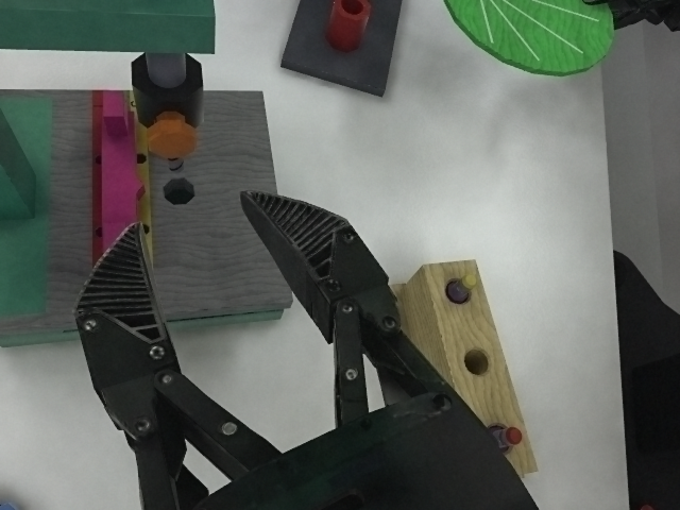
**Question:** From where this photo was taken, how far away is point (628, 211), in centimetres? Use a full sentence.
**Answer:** Point (628, 211) sits 155 centimetres from the camera.

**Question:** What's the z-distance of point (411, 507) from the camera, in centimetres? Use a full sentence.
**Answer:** Point (411, 507) lies at roughly 13 centimetres from the camera.

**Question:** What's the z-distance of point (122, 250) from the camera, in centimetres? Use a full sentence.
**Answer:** Point (122, 250) is at a depth of 21 centimetres.

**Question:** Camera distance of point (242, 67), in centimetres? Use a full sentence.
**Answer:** The distance between the lens and point (242, 67) is 49 centimetres.

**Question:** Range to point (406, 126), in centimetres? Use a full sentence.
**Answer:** Looking through the camera, point (406, 126) is about 50 centimetres away.

